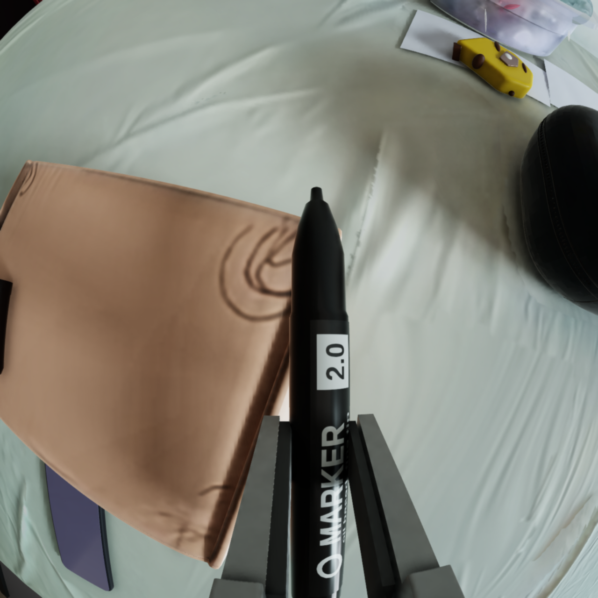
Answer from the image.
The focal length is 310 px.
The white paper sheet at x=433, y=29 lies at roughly 26 cm from the camera.
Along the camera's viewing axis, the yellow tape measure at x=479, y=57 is 22 cm out.
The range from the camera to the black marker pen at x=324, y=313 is 7 cm.
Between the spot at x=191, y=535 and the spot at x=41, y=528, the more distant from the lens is the spot at x=41, y=528.
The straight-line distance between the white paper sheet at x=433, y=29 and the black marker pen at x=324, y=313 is 43 cm.
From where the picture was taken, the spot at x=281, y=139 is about 23 cm away.
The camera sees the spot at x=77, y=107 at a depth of 25 cm.
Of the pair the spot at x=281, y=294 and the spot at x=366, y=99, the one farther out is the spot at x=366, y=99.
